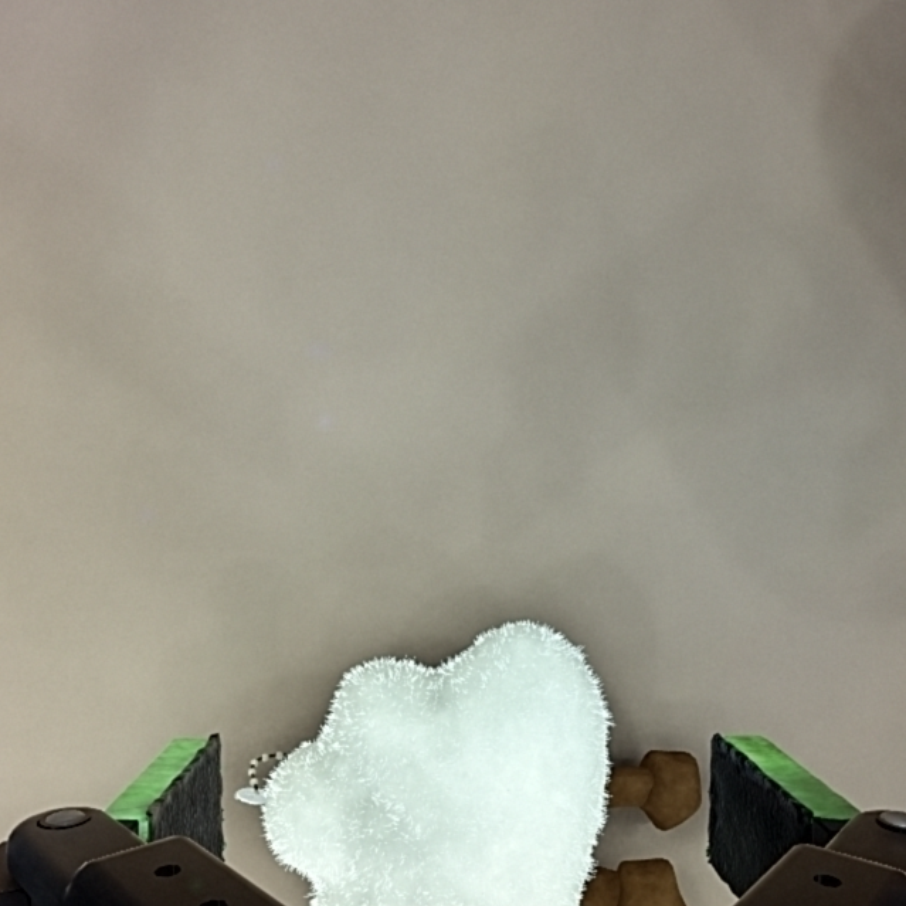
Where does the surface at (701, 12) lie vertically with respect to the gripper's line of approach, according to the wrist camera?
Up 18cm
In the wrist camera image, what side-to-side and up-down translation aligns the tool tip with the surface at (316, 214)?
Left 4cm / up 13cm
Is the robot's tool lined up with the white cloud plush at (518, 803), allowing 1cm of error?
No
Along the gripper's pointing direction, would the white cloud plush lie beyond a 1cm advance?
Yes
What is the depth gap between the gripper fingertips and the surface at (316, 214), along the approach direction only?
7cm
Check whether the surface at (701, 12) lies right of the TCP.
Yes
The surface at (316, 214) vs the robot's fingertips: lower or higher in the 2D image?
Higher
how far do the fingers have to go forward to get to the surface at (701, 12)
7cm
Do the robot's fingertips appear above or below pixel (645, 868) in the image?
Above
